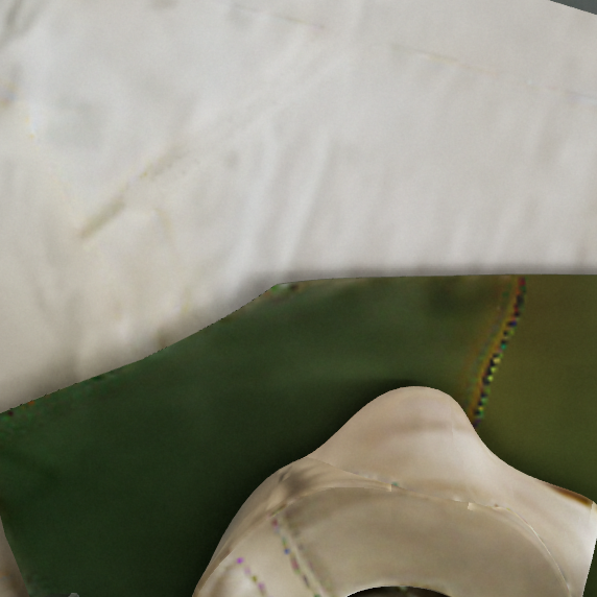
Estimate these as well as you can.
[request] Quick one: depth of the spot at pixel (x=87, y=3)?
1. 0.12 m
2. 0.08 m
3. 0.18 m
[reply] 3.
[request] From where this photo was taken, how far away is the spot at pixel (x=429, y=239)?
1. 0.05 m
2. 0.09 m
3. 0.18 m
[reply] 3.
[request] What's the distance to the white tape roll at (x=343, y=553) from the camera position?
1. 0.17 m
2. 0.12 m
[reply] 1.
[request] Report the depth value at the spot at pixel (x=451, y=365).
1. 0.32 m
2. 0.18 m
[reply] 2.
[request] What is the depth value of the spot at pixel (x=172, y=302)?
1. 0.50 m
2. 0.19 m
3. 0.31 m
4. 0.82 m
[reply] 2.
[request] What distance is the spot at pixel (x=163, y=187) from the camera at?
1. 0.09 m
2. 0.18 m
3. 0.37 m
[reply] 2.
